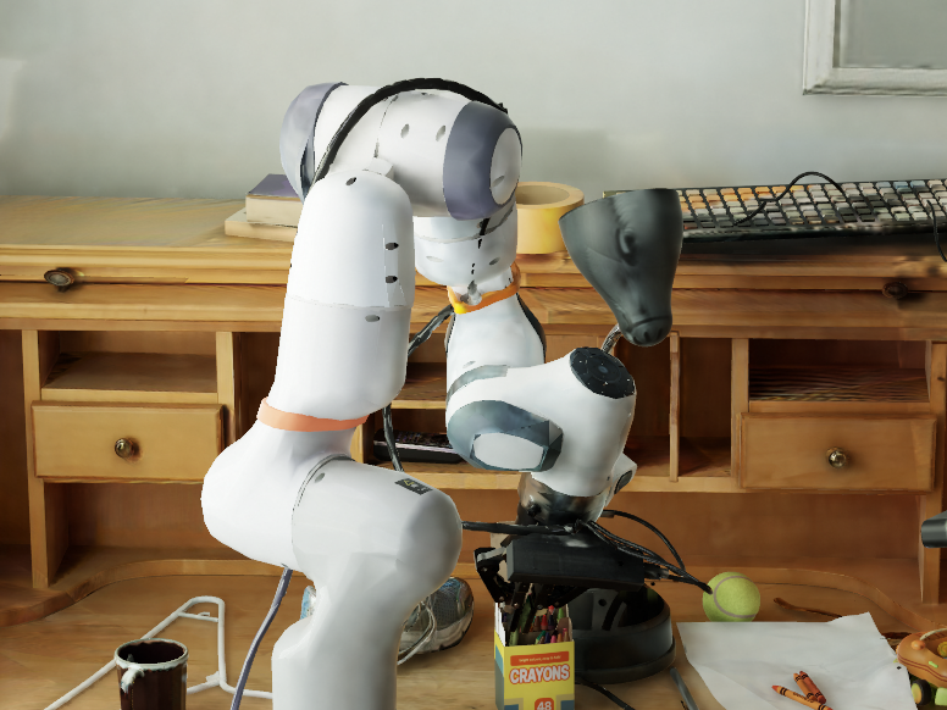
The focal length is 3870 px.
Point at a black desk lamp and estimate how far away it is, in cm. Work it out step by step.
Location: (625, 256)
Edges: (615, 195), (652, 345)
Apparent size = sqrt((652 - 615)**2 + (345 - 195)**2) = 154 px
Real size ~ 15.6 cm
Depth = focal length * real size / apparent size = 3870 * 15.6 / 154 = 392.0 cm
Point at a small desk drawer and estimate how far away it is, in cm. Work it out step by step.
Location: (843, 437)
Edges: (739, 450), (934, 452)
Apparent size = sqrt((934 - 739)**2 + (452 - 450)**2) = 195 px
Real size ~ 20.9 cm
Depth = focal length * real size / apparent size = 3870 * 20.9 / 195 = 414.8 cm
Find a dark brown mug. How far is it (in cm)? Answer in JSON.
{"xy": [166, 687], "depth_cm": 387.8}
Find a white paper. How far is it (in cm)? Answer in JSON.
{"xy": [847, 650], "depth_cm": 411.3}
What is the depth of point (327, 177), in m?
3.320
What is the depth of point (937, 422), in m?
4.150
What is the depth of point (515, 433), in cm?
366.5
